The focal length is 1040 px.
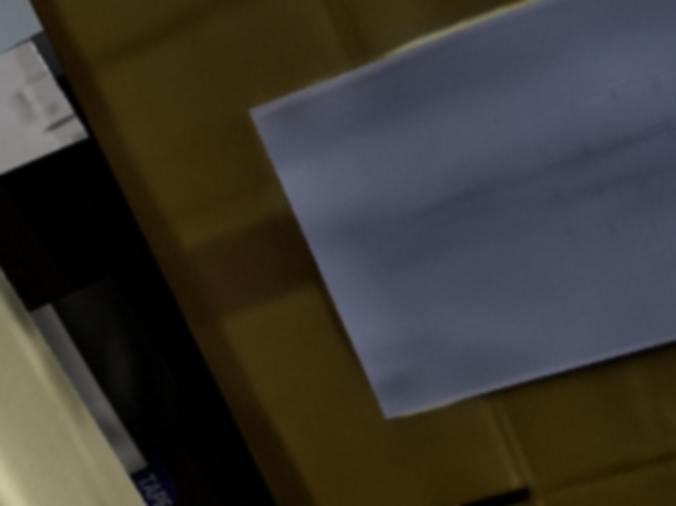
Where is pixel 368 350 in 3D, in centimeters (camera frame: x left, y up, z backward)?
(-1.7, -5.6, -60.3)

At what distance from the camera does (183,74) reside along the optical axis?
53.4 cm

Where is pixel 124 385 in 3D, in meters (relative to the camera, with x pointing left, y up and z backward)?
(0.170, -0.106, -0.817)

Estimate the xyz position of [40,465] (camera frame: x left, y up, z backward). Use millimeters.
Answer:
(133, -95, -456)

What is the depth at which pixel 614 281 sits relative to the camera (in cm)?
57.3

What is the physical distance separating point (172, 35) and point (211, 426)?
2.222 feet

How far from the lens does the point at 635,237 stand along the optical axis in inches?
22.06

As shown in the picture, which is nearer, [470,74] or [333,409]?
[470,74]

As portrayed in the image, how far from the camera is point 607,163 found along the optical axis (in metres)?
0.542

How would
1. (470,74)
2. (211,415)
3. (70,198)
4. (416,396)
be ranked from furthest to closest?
(211,415) > (70,198) > (416,396) > (470,74)

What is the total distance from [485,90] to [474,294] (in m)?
0.118

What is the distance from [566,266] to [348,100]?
0.149m

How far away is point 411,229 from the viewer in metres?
0.566

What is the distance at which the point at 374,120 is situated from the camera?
0.539m

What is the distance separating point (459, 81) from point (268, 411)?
23.3cm

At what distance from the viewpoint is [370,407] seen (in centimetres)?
62.1

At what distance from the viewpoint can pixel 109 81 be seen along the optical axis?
53.8 centimetres

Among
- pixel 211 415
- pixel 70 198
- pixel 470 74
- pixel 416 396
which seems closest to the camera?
pixel 470 74

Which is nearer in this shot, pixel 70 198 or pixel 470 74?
pixel 470 74

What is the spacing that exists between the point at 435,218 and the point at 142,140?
16.3 centimetres

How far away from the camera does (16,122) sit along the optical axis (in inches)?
23.11

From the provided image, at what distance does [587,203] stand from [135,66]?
0.247 m

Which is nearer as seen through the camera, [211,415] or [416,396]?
[416,396]
